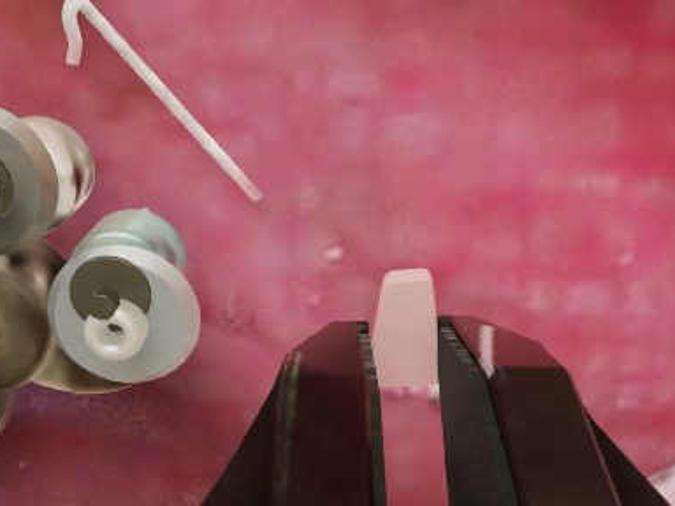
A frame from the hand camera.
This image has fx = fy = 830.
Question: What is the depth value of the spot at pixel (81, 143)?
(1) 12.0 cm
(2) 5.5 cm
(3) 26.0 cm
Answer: 1

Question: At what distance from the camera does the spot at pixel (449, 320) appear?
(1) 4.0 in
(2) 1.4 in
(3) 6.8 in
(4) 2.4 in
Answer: 1

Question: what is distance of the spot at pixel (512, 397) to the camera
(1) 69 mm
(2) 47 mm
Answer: 1

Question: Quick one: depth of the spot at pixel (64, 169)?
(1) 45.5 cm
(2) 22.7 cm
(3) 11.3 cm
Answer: 3

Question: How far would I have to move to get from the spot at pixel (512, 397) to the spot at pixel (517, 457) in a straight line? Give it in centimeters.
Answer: 0.7 cm

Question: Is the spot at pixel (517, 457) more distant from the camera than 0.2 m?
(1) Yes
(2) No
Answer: 2

